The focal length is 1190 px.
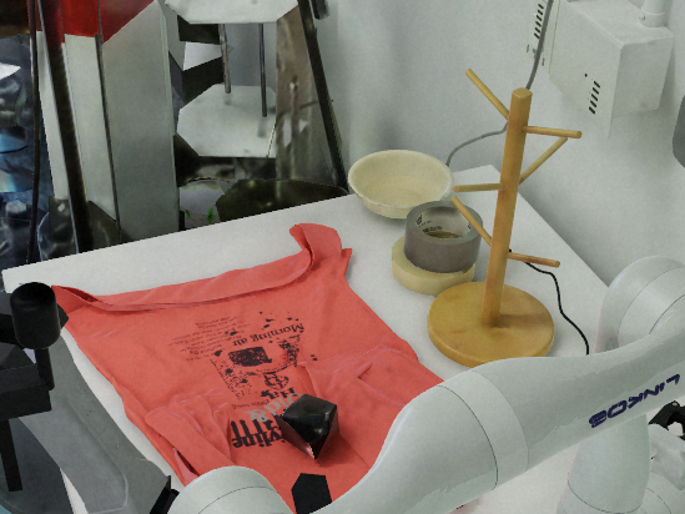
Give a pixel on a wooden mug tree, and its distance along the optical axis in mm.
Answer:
(485, 331), 1532 mm

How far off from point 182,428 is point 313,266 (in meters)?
0.361

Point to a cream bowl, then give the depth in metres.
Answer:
[383, 172], 1.822 metres

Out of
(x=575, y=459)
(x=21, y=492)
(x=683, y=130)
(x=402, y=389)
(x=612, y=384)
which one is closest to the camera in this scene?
(x=612, y=384)

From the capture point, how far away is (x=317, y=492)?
1079 mm

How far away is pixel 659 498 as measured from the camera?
1.244m

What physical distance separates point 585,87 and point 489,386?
0.638 m

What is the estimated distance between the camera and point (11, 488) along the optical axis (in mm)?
1466

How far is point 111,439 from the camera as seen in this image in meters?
1.032

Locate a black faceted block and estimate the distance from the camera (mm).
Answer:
(305, 416), 1344 mm

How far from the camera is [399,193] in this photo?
180.4 centimetres

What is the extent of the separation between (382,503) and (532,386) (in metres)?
0.157

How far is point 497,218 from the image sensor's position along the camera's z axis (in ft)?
4.744

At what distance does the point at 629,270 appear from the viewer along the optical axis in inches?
40.74

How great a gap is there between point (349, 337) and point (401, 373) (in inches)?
4.13

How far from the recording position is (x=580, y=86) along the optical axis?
147.4 cm

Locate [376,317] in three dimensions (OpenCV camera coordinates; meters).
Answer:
(0.044, 0.079, 1.563)

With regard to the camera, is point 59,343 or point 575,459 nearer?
point 59,343

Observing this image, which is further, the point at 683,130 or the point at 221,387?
the point at 221,387

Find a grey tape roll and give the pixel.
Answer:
(456, 255)

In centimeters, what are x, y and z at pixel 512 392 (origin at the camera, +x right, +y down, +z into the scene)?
(13.0, 10.5, 92.7)
